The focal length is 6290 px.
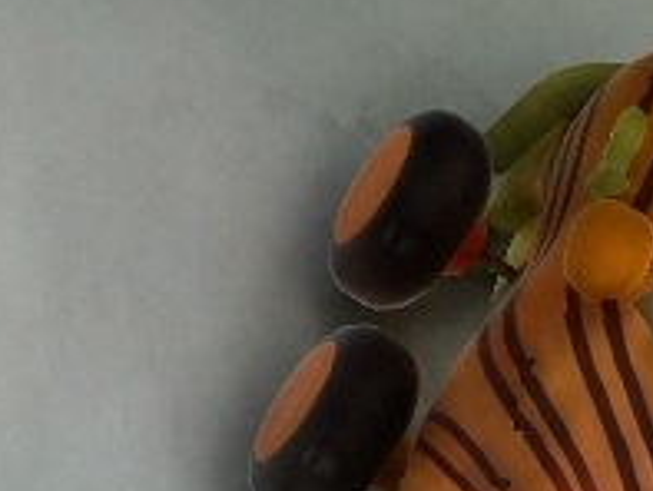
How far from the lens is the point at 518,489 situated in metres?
0.818

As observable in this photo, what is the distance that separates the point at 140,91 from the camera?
0.885 m

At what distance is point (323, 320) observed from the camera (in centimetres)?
88.2

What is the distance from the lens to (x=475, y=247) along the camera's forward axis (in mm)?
879

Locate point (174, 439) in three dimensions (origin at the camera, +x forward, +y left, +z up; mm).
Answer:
(856, 21, -26)

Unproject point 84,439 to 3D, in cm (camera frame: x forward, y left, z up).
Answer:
(84.8, 3.3, -2.6)

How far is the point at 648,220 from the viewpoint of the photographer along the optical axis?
2.747 ft

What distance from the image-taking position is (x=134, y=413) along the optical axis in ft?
2.804

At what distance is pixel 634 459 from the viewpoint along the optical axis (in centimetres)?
82.0

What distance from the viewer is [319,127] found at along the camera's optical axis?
2.953 feet

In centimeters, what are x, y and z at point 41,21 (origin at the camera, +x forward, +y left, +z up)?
(88.2, 4.0, 3.1)

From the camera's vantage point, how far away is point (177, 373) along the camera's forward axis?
86.2 centimetres
